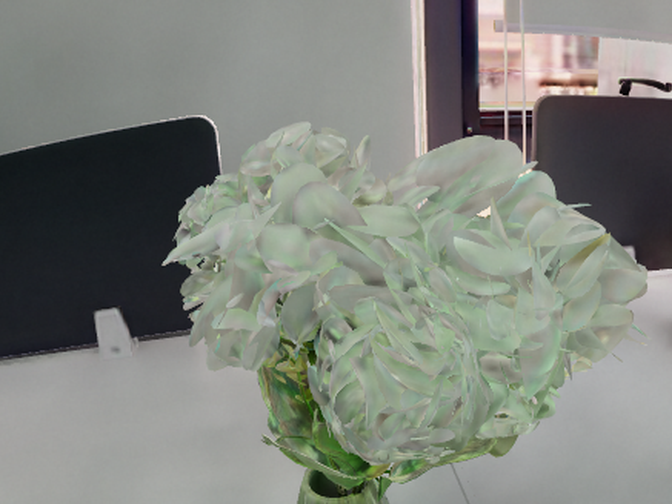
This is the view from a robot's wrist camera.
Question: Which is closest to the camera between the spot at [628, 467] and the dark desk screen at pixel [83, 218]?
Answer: the spot at [628, 467]

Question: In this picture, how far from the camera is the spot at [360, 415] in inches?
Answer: 5.6 inches

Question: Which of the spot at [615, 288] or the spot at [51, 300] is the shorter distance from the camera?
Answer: the spot at [615, 288]

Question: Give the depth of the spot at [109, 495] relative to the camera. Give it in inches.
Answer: 17.4 inches

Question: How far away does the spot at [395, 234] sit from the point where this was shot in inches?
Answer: 6.3 inches

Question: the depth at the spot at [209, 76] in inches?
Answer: 29.9 inches

